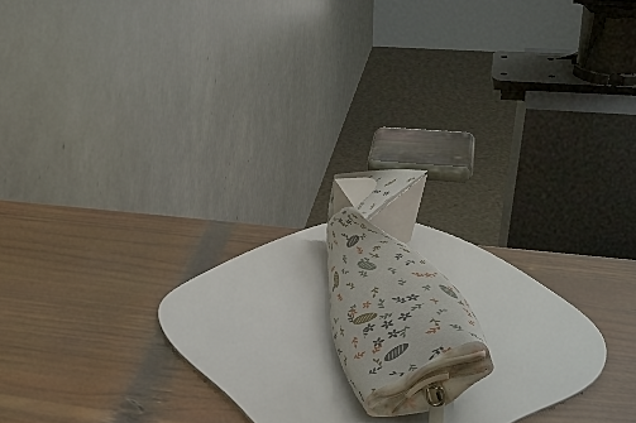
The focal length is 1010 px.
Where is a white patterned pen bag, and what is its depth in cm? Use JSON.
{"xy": [429, 346], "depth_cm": 52.5}
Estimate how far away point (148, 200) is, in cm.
125.8
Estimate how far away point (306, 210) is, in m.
2.382
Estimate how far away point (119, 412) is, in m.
0.561
